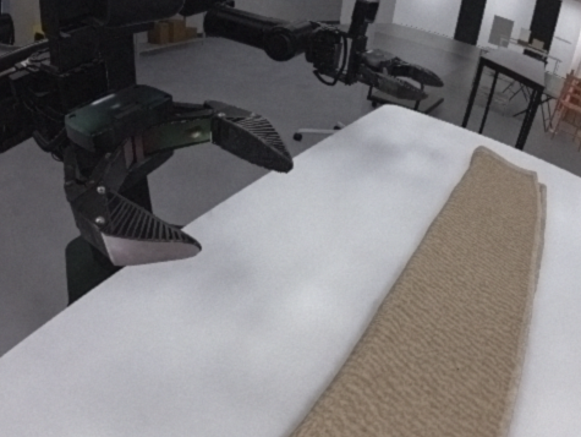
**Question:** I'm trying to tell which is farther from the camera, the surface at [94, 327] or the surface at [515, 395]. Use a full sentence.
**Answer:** Of the two, the surface at [94, 327] and the surface at [515, 395], the farther is the surface at [94, 327].

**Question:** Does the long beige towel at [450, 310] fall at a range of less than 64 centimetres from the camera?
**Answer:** Yes

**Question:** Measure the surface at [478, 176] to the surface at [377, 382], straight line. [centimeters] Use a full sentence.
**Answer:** The direct distance between the surface at [478, 176] and the surface at [377, 382] works out to 46.2 centimetres.

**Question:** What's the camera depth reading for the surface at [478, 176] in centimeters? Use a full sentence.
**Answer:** The range from the camera to the surface at [478, 176] is 59.9 centimetres.

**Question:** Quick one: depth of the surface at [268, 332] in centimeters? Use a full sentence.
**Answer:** Relative to the camera, the surface at [268, 332] sits at a depth of 33.0 centimetres.

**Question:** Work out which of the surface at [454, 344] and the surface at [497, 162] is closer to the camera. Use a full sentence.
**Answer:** Of the surface at [497, 162] and the surface at [454, 344], the one nearer the lens is the surface at [454, 344].

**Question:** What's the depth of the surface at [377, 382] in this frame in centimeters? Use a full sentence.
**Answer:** Along the camera's viewing axis, the surface at [377, 382] is 28.0 centimetres out.

